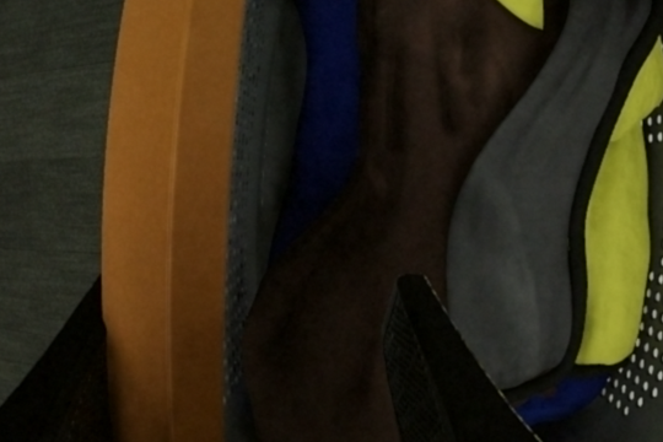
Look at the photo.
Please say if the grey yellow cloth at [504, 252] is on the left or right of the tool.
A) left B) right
B
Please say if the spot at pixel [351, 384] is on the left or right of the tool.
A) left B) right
B
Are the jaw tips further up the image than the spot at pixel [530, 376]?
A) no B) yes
B
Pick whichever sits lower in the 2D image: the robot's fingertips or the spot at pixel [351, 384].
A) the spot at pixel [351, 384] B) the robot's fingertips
A
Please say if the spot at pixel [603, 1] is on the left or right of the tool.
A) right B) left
A
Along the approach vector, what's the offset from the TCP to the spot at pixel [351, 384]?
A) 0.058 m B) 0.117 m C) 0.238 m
A
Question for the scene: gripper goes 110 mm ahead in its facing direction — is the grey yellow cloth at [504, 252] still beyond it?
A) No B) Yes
A
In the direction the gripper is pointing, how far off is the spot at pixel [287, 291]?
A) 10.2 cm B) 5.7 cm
A
